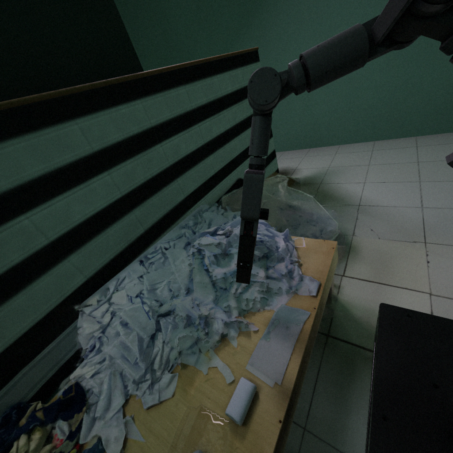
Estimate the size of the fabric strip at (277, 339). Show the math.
Actual size ≈ 23.0 cm
Edge pixels: (261, 379), (292, 307)
Size in pixels = √((292 − 261)² + (379 − 307)²) = 78 px
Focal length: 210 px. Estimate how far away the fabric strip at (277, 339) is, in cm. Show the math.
Distance = focal length × actual size ÷ size in pixels = 210 × 23.0 ÷ 78 = 61.9 cm
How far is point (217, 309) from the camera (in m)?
0.71
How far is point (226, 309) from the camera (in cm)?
71.6
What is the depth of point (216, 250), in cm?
77.5
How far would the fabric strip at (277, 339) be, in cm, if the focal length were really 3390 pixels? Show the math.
Distance = focal length × actual size ÷ size in pixels = 3390 × 23.0 ÷ 78 = 999.6 cm
